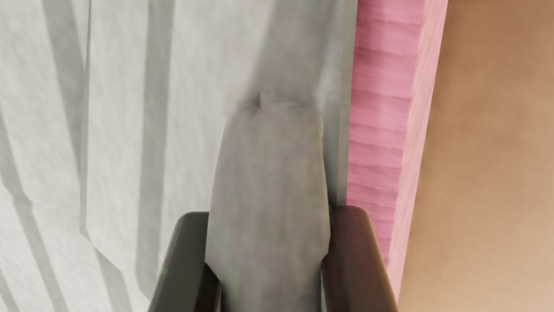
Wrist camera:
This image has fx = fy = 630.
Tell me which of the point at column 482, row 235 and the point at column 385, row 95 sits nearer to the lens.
The point at column 385, row 95

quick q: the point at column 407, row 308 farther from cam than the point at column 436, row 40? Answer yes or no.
Yes

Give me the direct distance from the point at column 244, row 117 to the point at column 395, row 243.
7.9cm

